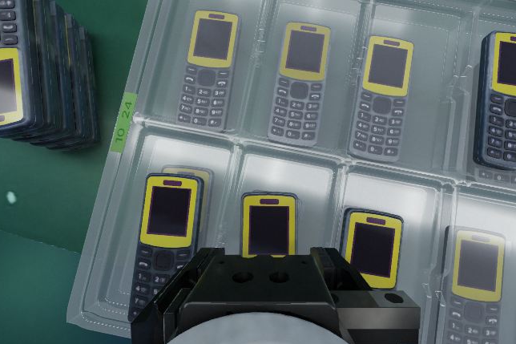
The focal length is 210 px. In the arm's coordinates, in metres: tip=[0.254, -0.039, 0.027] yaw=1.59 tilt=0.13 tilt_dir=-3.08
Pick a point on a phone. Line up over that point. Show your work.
Phone: at (78, 71)
Where the gripper would land: (269, 244)
Error right in the image ≈ -0.176 m
Error up in the image ≈ 0.151 m
Image right, in the arm's axes = (cos(yaw), sin(yaw)) = (cos(1.59), sin(1.59)) = (-0.019, 1.000)
Image up, in the arm's axes = (-sin(yaw), cos(yaw)) = (-1.000, -0.019)
Move = error right × image right + error up × image up = -0.176 × (-0.019, 1.000) + 0.151 × (-1.000, -0.019) = (-0.148, -0.179) m
New position = tip + move = (0.254, -0.039) + (-0.148, -0.179) = (0.106, -0.218) m
Length of the move = √((-0.148)² + (-0.179)²) = 0.232 m
Already lined up (within 0.02 m)? 0.232 ≥ 0.02, so no
